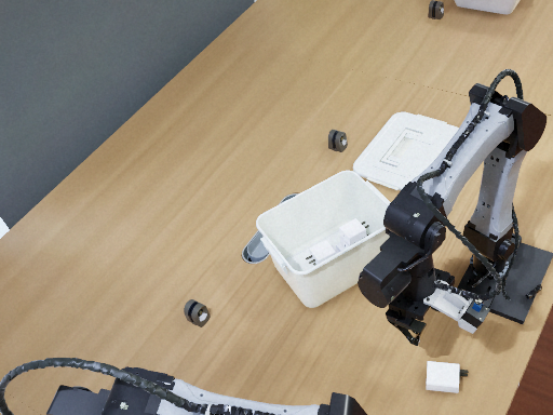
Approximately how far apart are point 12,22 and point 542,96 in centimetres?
131.8

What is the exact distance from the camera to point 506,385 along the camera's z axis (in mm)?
1154

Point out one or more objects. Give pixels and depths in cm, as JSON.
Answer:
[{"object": "grey clip", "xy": [192, 316], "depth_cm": 131.8}, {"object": "white charger", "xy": [439, 380], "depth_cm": 115.1}]

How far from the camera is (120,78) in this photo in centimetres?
188.4

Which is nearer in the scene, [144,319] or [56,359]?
[56,359]

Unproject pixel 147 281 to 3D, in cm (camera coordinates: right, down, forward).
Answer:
(-28.9, 16.5, 145.2)

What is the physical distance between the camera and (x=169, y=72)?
2.05 meters

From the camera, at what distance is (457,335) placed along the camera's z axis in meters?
1.24

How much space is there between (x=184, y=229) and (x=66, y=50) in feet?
1.93

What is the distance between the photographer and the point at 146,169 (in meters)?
1.72

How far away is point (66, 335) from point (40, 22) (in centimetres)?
77.5

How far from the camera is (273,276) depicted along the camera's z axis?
1.40m

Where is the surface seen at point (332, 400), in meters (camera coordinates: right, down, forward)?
(0.058, 0.202, 0.679)

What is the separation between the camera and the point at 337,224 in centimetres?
146.1

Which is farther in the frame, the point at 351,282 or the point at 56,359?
the point at 351,282

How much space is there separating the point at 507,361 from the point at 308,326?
0.38 meters

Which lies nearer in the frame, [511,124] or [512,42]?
[511,124]

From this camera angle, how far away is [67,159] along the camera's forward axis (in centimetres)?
181.4
